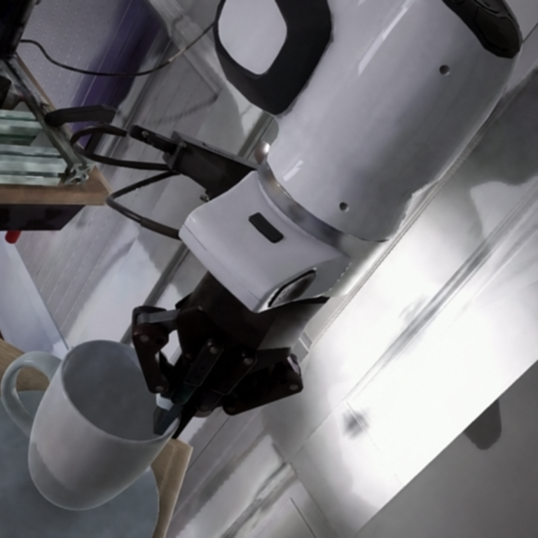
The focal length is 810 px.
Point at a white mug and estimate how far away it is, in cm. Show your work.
Location: (97, 403)
Edge pixels: (36, 351), (132, 483)
Size in pixels = √((132 - 36)² + (483 - 351)²) = 163 px
Physical size ≈ 11.8 cm
Depth = focal length × physical size / size in pixels = 810 × 11.8 / 163 = 58.6 cm
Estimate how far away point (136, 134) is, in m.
0.528
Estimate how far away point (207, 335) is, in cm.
52.3
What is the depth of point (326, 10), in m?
0.421
